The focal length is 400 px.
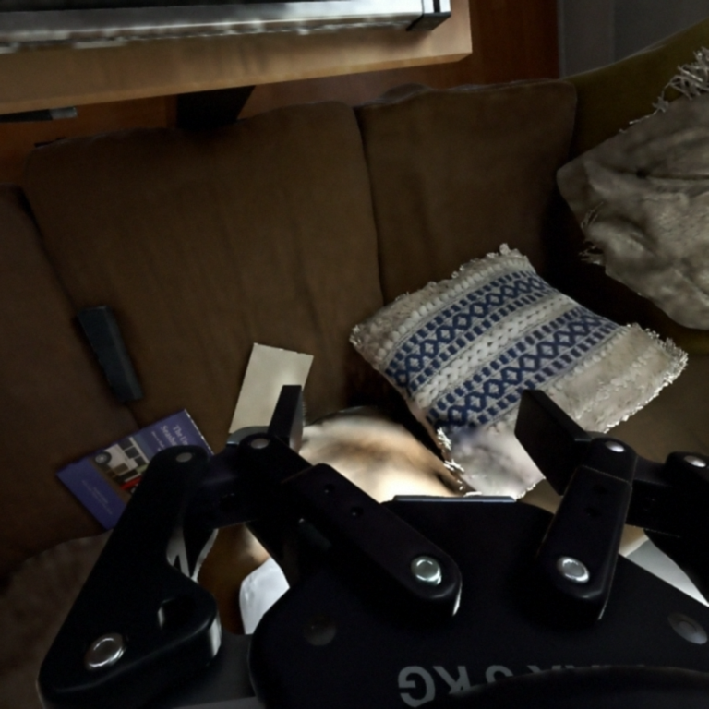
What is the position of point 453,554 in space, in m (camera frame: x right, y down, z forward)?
(0.020, 0.040, 0.080)

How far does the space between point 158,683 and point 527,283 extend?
910 mm

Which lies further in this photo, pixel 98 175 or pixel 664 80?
pixel 664 80

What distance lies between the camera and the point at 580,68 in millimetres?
1345

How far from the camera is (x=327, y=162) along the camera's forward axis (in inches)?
28.05

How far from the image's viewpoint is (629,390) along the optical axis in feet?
2.323

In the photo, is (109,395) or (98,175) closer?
(98,175)

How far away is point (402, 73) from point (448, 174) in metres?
0.598

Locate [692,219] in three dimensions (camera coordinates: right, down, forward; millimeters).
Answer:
(648, -259, 774)

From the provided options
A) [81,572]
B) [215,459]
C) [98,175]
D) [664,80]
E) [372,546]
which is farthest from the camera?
[664,80]

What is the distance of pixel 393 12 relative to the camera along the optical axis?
0.429 meters

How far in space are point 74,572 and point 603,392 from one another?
95.8 cm

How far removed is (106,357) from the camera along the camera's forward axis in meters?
0.671

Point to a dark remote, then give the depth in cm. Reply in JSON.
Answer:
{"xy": [96, 321], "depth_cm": 64.6}

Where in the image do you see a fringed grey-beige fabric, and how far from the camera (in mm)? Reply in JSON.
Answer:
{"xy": [639, 186], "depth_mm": 834}

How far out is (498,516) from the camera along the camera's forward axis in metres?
0.090

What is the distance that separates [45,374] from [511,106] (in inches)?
39.73

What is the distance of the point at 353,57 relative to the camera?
0.461m

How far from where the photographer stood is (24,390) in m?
0.644
